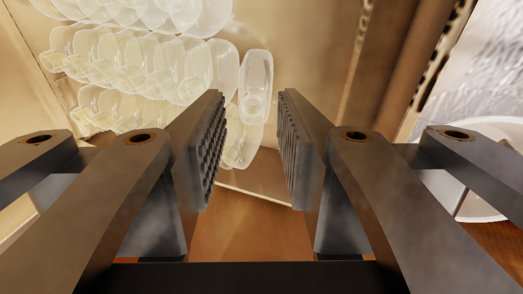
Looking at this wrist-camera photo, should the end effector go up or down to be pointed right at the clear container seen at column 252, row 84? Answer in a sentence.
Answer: Nudge it up.
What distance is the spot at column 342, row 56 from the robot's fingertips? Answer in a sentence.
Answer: It's 6.1 centimetres.
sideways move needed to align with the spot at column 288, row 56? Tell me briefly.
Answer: 2.1 centimetres right.
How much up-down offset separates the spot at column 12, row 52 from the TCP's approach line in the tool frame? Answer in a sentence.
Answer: That's 2.4 centimetres up, gripper frame.
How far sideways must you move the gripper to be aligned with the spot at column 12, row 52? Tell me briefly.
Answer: 13.5 centimetres left, roughly.
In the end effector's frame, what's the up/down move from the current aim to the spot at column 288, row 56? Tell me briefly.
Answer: 2.2 centimetres up.
